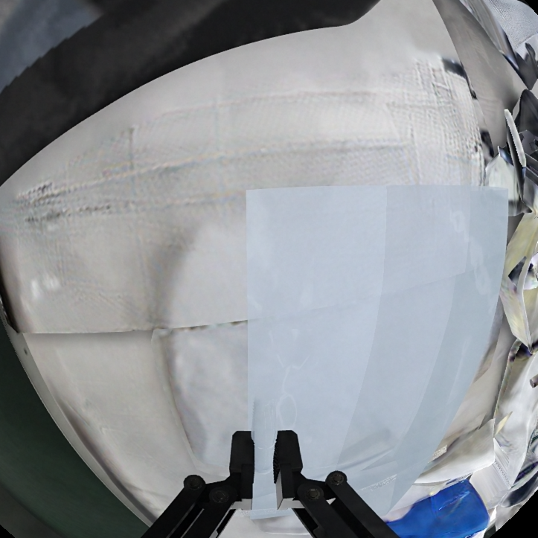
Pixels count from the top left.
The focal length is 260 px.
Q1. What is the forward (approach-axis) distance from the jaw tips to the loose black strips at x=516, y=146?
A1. 0.9 centimeters

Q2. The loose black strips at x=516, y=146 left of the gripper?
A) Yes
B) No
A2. B

